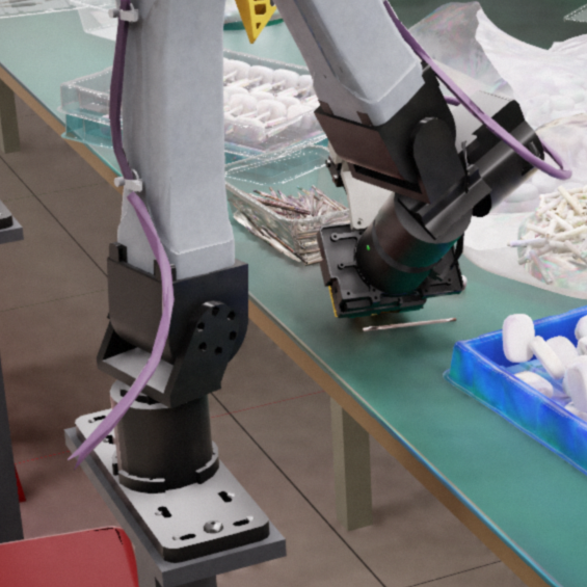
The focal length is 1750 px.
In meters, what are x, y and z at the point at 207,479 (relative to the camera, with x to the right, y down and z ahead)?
(-0.055, 0.119, 1.125)

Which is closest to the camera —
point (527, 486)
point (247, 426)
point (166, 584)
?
point (166, 584)

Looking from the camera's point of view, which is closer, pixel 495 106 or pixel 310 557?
pixel 495 106

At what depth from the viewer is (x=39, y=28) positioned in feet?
7.515

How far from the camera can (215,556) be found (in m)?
1.058

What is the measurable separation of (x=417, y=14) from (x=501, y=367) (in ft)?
3.641

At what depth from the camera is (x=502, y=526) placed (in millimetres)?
1077

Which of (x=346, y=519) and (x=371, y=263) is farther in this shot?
(x=346, y=519)

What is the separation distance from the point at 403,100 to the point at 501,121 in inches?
4.56

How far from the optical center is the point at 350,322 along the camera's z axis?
1.372m

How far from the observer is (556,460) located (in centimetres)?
114.9

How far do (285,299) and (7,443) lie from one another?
0.467m

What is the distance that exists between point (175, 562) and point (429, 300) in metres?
0.423

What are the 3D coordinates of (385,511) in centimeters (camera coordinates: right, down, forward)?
(13.6, 32.1, 257.9)

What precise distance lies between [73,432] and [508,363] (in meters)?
0.319

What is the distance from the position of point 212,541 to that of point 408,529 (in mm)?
1499

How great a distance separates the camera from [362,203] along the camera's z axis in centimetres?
131.1

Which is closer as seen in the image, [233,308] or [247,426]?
[233,308]

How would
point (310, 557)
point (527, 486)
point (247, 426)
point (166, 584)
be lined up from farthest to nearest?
1. point (247, 426)
2. point (310, 557)
3. point (527, 486)
4. point (166, 584)

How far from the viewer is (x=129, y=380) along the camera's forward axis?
111.0cm

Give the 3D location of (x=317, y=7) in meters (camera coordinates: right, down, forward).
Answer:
(0.015, -0.177, 1.090)

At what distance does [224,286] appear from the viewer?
1.090 metres

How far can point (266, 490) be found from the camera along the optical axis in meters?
2.655
